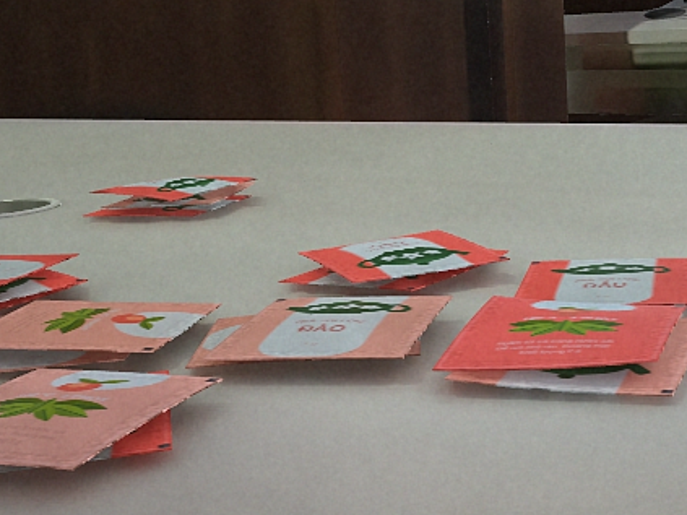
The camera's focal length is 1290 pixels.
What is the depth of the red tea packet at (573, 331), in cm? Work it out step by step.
Actual size ≈ 6.5 cm
Edge pixels: (458, 334), (672, 329)
Size in pixels = √((672 - 458)² + (334 - 329)²) = 214 px
Distance from the camera = focal length × actual size / size in pixels = 1290 × 6.5 / 214 = 39.2 cm
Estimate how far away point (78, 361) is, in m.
0.425
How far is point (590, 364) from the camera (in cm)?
36.0
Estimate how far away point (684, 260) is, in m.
0.502
